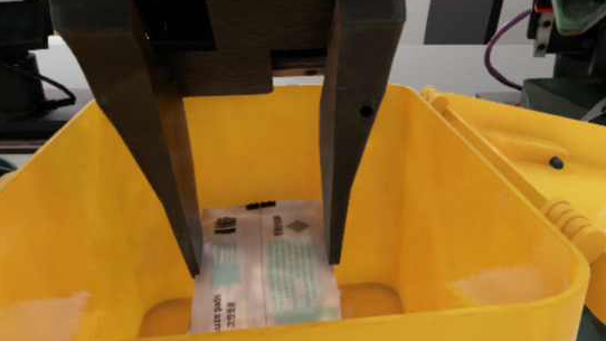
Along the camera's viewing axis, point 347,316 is 12.8 in out.
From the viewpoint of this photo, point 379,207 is 13.2 in away.
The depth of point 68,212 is 9.5 in.
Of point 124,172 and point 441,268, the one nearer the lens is point 441,268.
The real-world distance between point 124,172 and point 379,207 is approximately 5.4 in.
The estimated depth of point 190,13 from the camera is 9.1 in.
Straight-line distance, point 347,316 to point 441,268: 3.6 in.
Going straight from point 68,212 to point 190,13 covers 3.5 in.
